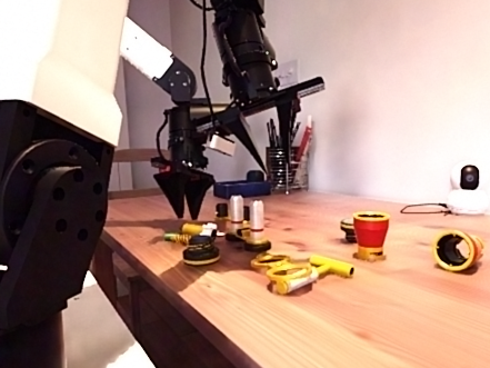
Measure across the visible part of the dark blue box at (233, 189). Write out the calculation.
Real size ≈ 19.1 cm
Edges: (213, 191), (270, 187)
Size in the image = sqrt((270 - 213)^2 + (191 - 187)^2) = 57 px
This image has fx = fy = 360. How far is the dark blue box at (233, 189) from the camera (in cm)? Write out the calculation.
Depth = focal length * real size / size in the image = 360 * 19.1 / 57 = 120.6 cm
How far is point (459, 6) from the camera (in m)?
0.859
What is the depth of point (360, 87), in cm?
111.8
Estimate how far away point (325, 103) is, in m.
1.248
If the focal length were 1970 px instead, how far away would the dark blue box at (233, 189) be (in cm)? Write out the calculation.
Depth = focal length * real size / size in the image = 1970 * 19.1 / 57 = 660.1 cm
